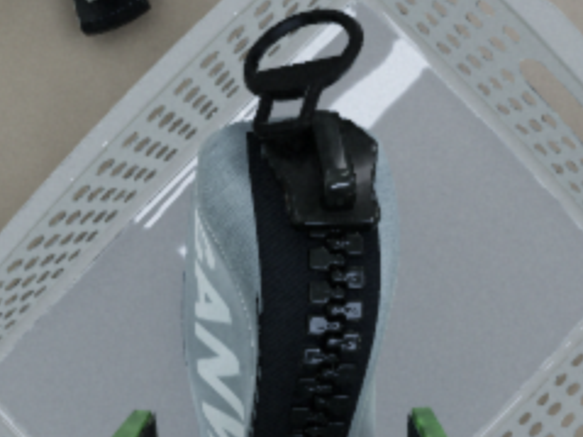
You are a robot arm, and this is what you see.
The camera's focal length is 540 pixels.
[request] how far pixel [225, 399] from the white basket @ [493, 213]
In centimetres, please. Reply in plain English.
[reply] 13.6cm or so.
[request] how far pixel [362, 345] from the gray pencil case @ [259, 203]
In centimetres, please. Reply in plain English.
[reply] 4.6cm or so.
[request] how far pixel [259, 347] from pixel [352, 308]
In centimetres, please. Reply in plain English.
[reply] 2.6cm or so.
